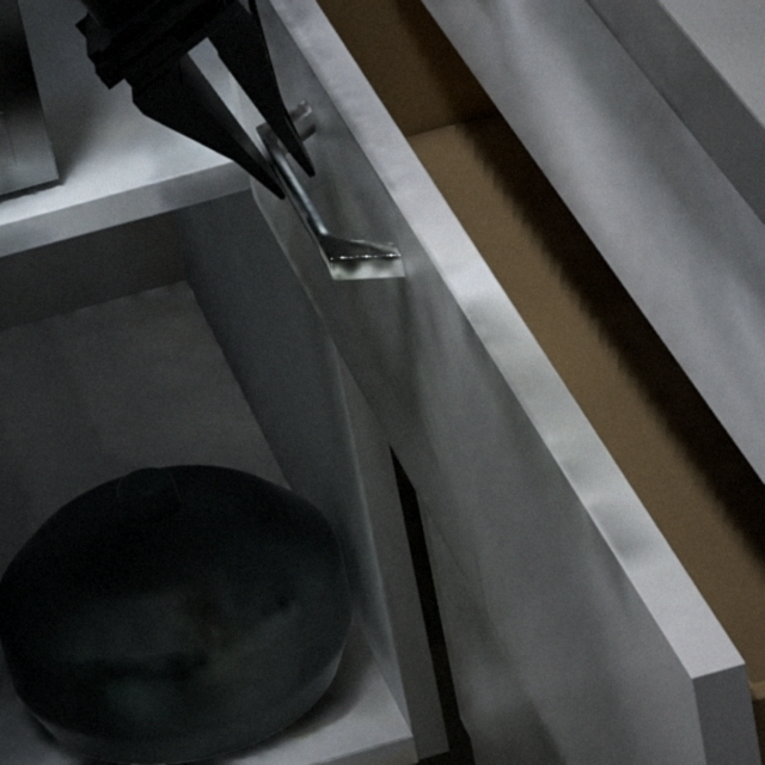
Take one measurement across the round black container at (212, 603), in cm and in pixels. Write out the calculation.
Actual size ~ 20.1 cm
Edge pixels: (3, 656), (345, 570)
Size in the image = sqrt((345 - 3)**2 + (656 - 570)**2) = 353 px
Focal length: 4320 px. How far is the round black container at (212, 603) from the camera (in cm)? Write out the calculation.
Distance = focal length * actual size / size in the image = 4320 * 20.1 / 353 = 246.0 cm
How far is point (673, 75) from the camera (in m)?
1.337
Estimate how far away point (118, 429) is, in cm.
280.5
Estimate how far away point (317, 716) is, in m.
2.468
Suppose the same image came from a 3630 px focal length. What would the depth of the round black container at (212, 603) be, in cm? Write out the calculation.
Distance = focal length * actual size / size in the image = 3630 * 20.1 / 353 = 206.7 cm
